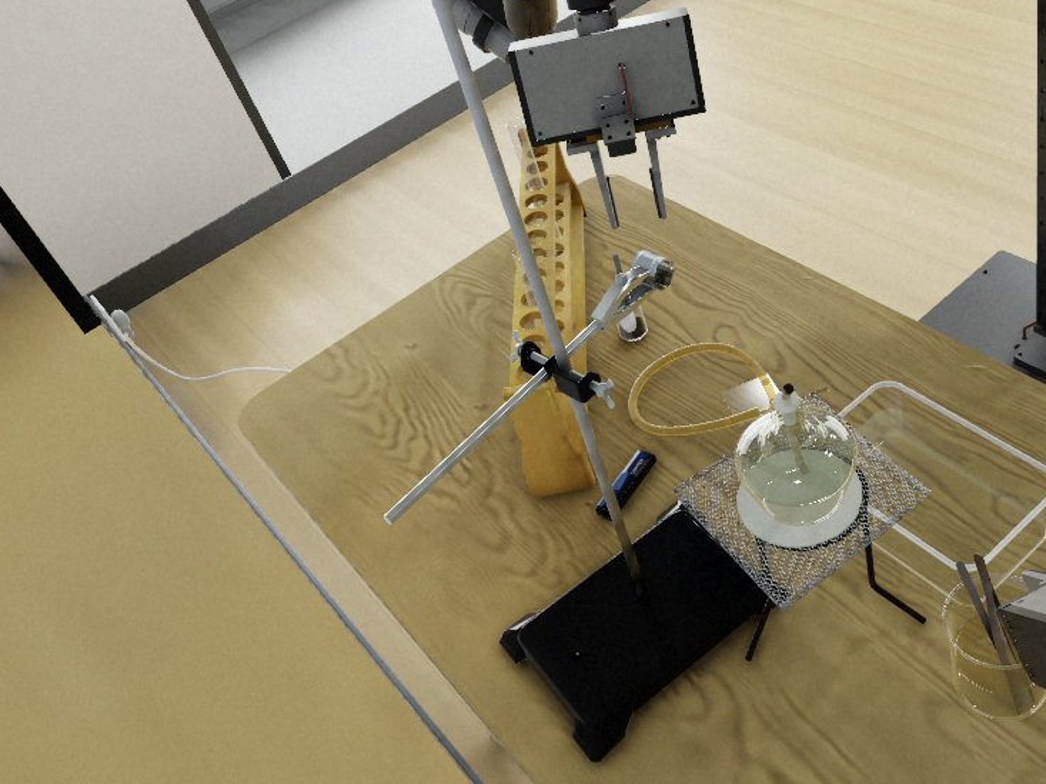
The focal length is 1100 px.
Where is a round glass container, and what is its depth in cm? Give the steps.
Location: (801, 440)
Edge pixels: (753, 421), (842, 501)
Apparent span = √((842 - 753)² + (501 - 421)²) = 120 px
Physical span ≈ 9.0 cm
Depth = focal length · physical span / apparent span = 1100 · 9.0 / 120 = 82.5 cm
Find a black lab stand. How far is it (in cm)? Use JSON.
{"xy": [645, 597], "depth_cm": 95.2}
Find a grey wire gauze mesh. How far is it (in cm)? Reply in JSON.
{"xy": [744, 499], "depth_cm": 86.9}
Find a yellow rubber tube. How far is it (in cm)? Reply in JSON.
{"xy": [638, 384], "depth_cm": 119.0}
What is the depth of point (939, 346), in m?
1.15
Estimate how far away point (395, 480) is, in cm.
117.3
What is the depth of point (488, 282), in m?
1.41
